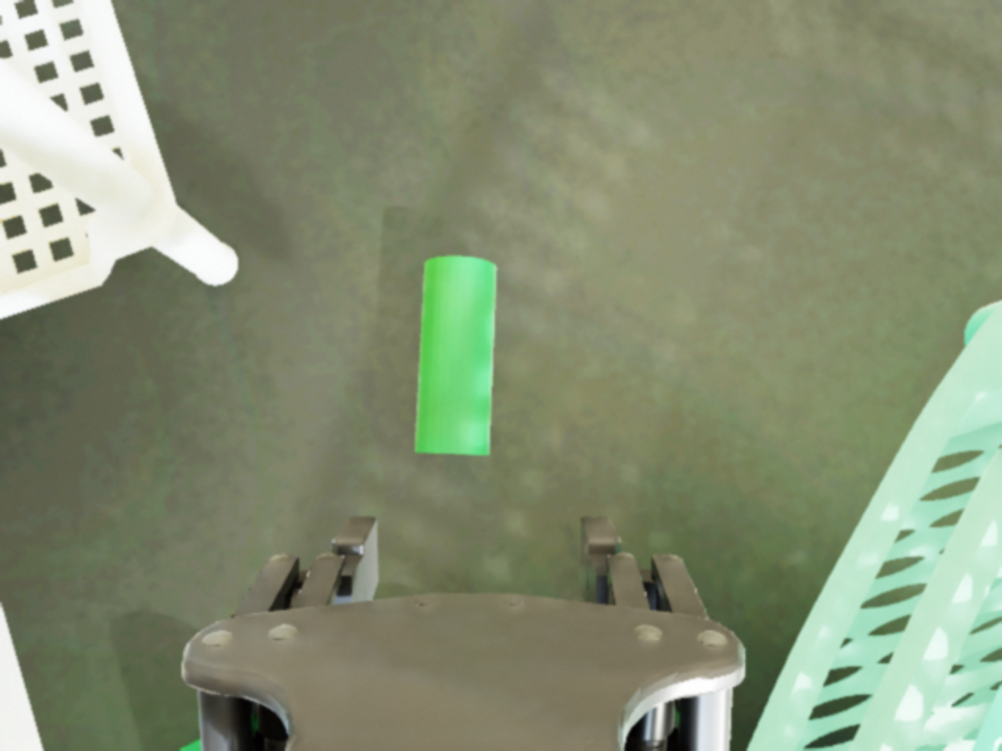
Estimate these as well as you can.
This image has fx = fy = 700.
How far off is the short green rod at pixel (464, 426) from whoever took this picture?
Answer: Its depth is about 275 mm.
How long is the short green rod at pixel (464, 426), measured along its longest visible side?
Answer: Around 78 mm long.
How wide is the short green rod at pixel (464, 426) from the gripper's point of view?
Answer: I'd say 30 mm.
